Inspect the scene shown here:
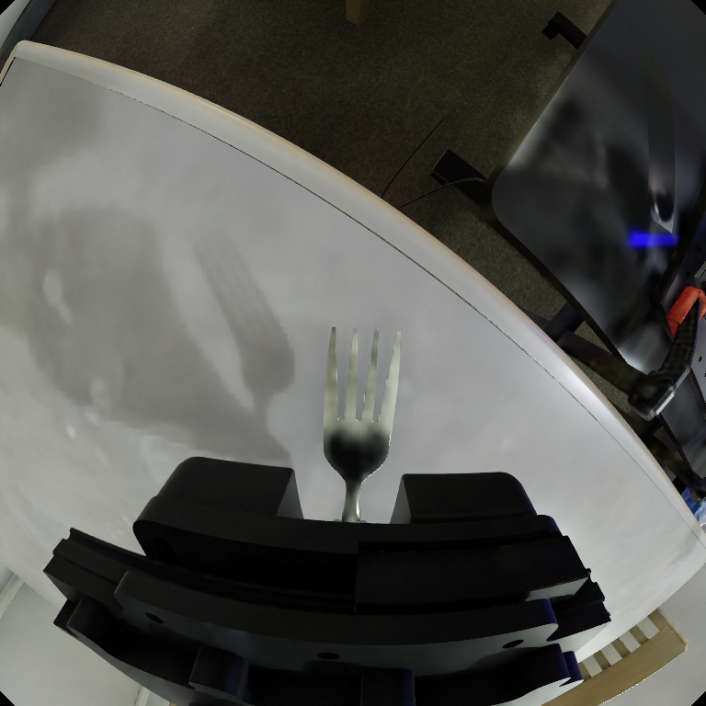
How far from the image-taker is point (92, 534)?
207mm

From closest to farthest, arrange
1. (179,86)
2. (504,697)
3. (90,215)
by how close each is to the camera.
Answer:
(504,697) < (90,215) < (179,86)

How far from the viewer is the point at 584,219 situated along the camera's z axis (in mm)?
154

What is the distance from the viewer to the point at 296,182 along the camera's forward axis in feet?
0.419

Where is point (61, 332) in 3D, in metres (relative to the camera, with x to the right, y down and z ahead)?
(-0.172, -0.012, 0.146)

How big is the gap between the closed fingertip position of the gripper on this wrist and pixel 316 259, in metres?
0.123

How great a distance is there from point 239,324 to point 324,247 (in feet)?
0.170

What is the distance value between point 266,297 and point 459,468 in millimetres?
137

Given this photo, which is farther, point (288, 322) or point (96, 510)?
point (96, 510)

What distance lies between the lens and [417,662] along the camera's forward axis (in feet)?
0.082

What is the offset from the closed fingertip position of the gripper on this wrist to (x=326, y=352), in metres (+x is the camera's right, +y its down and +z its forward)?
(-0.010, -0.083, 0.006)

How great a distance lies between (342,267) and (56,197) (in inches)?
6.58

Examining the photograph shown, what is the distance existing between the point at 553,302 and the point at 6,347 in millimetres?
1163

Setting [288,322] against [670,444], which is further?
[670,444]

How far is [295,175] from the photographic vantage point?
4.95 inches

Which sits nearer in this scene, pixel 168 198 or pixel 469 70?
pixel 168 198

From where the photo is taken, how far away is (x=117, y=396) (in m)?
0.159

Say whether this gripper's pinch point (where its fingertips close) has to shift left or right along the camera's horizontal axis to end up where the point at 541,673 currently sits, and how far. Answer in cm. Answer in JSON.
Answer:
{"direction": "right", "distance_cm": 2.4}

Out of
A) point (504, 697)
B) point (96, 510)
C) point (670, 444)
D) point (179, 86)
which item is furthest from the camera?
point (670, 444)

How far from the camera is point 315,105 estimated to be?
72.2 centimetres

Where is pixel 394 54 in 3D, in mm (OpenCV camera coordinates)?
(115, -821, 666)

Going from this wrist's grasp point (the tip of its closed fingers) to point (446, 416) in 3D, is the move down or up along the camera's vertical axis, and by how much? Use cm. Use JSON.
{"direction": "up", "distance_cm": 5.0}

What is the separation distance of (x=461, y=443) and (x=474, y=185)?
74.2 cm

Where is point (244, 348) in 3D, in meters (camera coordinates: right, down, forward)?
(-0.051, -0.002, 0.151)

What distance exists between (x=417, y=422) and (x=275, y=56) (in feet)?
3.350

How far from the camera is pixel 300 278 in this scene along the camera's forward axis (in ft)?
0.462

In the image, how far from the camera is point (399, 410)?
0.163m
